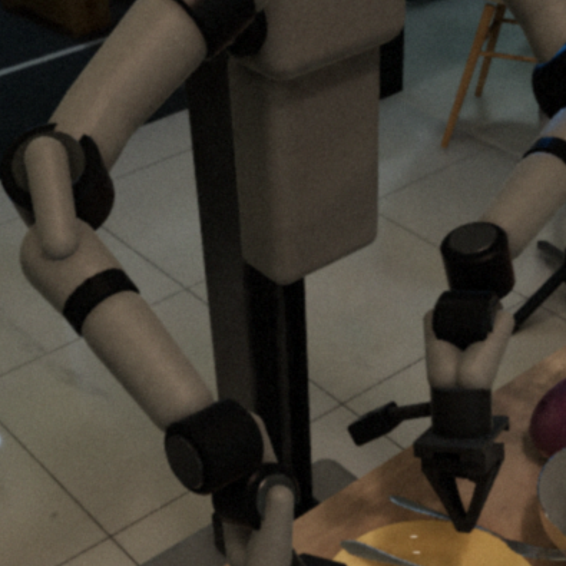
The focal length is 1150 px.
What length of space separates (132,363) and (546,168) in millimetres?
475

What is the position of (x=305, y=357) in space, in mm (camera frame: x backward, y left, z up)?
(-1689, -34, -109)

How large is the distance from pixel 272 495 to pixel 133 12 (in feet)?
1.493

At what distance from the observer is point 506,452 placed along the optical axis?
51.13 inches

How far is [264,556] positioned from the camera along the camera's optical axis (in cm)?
92.1

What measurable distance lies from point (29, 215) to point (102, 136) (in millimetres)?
94

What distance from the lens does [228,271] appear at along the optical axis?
5.198 ft

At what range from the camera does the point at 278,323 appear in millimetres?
1623

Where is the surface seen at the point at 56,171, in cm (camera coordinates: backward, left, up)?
(-97.8, 18.8, 9.2)

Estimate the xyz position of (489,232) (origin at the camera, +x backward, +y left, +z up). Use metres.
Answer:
(-1.084, -0.193, 0.047)

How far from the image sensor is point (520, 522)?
120.8 centimetres

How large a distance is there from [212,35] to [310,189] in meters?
0.337

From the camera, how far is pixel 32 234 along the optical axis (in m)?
0.983

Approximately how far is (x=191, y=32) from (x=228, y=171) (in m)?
0.425

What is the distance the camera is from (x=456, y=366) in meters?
1.052

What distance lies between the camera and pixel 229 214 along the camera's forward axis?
152.0 cm

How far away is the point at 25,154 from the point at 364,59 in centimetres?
48.9

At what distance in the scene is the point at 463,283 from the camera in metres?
1.084
